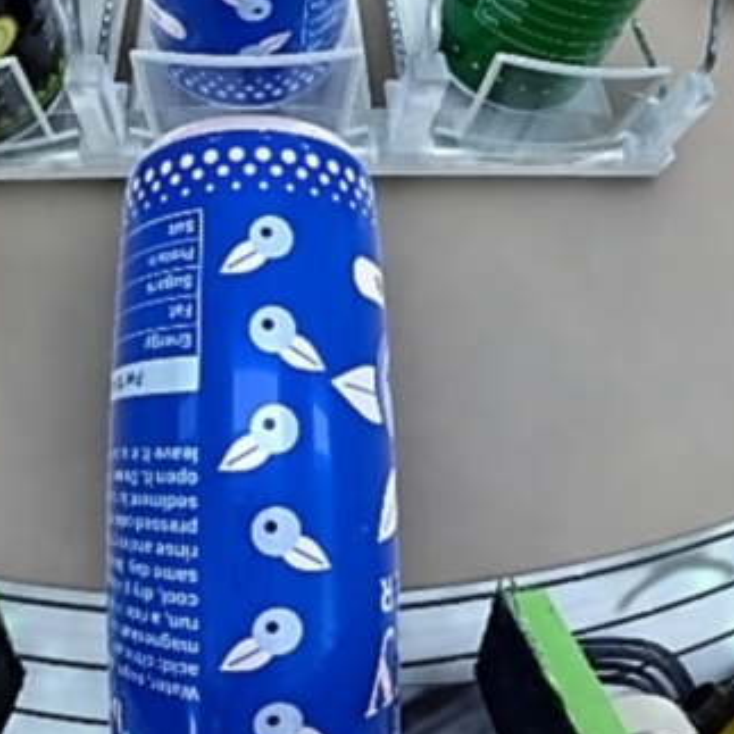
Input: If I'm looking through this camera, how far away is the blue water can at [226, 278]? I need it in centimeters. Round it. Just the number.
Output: 9
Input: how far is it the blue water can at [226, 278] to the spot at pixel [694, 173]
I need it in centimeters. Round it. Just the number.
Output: 16
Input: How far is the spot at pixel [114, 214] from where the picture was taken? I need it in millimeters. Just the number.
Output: 145
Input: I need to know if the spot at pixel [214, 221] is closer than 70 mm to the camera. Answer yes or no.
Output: No.
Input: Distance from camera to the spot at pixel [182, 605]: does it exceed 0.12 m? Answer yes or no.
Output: No.
